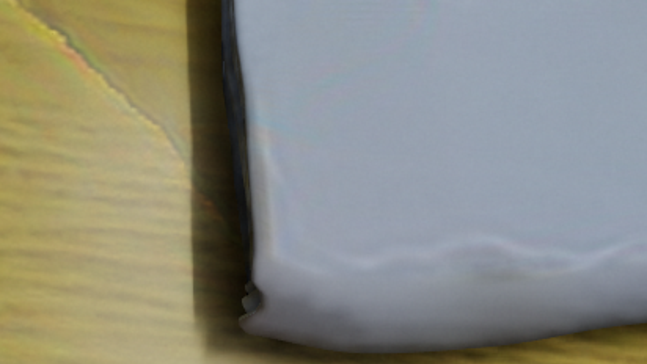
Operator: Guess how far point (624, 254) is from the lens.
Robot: ~19.2 cm
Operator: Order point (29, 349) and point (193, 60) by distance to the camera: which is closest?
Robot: point (29, 349)
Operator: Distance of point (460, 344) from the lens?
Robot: ~18.9 cm
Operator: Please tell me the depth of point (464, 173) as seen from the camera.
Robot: ~18.7 cm
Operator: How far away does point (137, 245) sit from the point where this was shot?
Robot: ~19.4 cm
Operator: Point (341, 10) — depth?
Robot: ~19.4 cm
